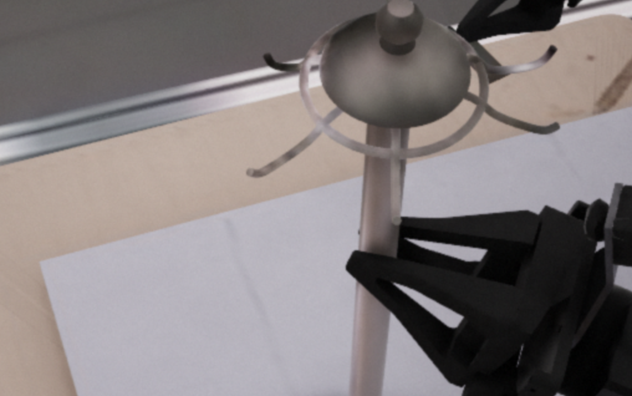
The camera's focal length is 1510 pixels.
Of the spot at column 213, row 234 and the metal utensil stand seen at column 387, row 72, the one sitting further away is the spot at column 213, row 234.
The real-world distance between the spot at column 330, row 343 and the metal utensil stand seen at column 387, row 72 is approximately 44.7 centimetres.
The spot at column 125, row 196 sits 108.8 centimetres from the camera.
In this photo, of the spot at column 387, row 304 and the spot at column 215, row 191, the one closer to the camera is the spot at column 387, row 304.
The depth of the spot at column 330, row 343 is 99.9 centimetres.
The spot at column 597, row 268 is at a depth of 66.7 centimetres.
